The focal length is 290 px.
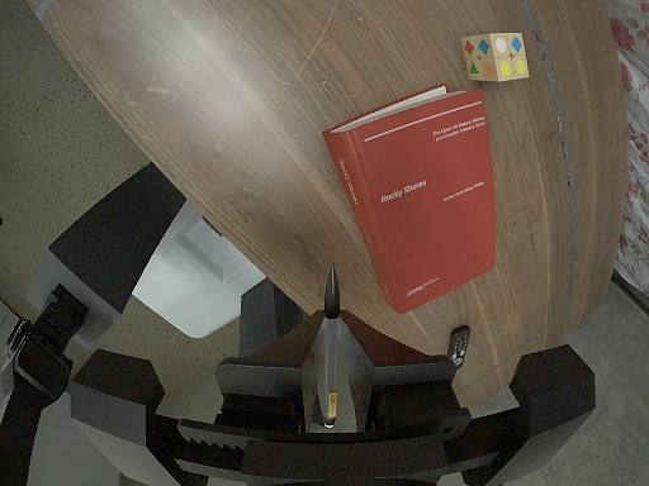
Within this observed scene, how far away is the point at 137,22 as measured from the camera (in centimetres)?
16.3

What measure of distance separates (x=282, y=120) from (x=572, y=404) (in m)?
0.276

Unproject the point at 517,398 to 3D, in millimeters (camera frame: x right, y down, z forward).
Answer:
(60, 48, 65)

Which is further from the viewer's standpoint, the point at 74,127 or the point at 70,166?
the point at 70,166

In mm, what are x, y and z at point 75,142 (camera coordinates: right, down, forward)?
(-1066, -431, 836)

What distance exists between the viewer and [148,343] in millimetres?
1438

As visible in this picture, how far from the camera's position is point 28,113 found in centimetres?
68.4

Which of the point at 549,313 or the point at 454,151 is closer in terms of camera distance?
the point at 454,151

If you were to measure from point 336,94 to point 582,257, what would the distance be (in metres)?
0.655

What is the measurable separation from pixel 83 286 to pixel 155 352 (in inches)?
60.85

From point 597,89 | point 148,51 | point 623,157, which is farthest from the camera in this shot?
point 623,157

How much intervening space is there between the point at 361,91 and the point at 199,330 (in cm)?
100.5

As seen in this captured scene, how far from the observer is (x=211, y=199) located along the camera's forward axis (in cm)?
26.6

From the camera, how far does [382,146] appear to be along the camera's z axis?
23.5cm

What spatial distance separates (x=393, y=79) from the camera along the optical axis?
0.787ft

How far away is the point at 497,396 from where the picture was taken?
0.717 m

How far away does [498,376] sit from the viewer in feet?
2.132
